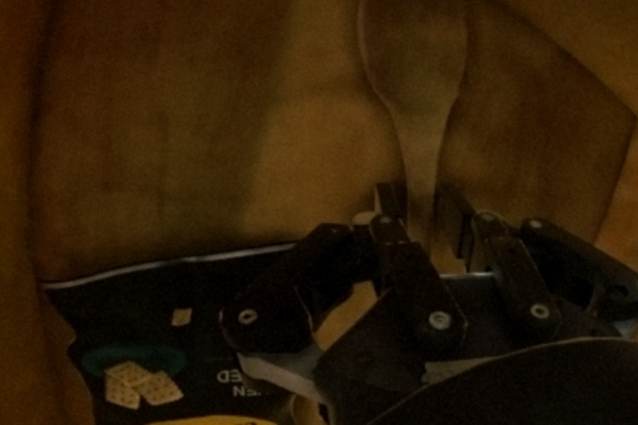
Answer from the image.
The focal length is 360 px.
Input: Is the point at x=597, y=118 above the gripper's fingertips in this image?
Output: Yes
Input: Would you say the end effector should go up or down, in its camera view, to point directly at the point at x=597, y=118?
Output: Up
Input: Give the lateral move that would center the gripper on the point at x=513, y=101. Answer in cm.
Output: Right: 6.1 centimeters
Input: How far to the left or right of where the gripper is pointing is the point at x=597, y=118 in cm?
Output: Right: 14.9 centimeters
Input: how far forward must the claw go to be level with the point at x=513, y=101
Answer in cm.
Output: 3.4 centimeters
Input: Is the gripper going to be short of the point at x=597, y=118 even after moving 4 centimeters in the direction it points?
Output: Yes
